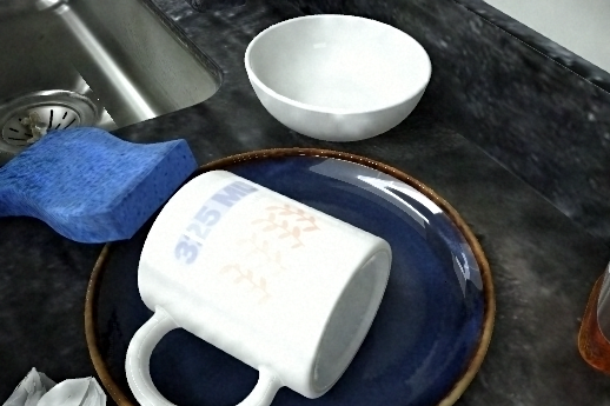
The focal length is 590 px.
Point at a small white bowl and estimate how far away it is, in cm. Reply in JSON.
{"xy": [352, 78], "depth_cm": 49.5}
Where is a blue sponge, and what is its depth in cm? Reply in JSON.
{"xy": [86, 203], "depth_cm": 31.6}
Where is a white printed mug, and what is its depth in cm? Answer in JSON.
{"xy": [307, 304], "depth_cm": 24.3}
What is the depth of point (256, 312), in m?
0.25
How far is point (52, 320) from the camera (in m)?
0.32
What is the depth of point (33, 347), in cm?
30.7
